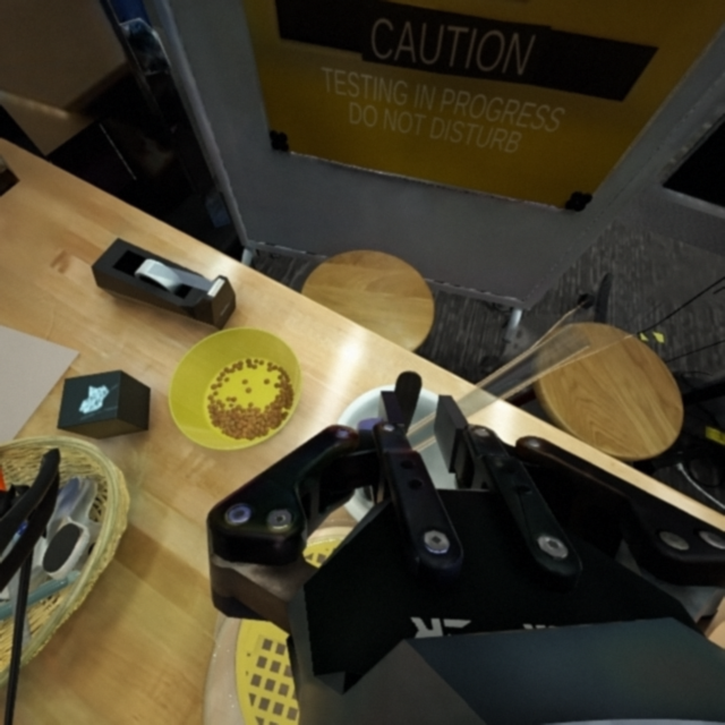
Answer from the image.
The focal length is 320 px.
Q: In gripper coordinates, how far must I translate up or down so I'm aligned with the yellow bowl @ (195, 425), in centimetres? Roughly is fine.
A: down 7cm
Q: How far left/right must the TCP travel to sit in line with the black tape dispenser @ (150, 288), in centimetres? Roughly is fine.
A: left 25cm
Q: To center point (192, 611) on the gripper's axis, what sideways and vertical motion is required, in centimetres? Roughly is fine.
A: left 17cm, then down 20cm
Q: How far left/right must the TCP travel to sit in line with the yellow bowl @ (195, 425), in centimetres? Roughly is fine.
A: left 18cm
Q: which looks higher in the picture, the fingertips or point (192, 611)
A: the fingertips
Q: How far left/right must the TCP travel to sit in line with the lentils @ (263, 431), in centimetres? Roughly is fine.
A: left 13cm
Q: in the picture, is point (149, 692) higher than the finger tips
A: no
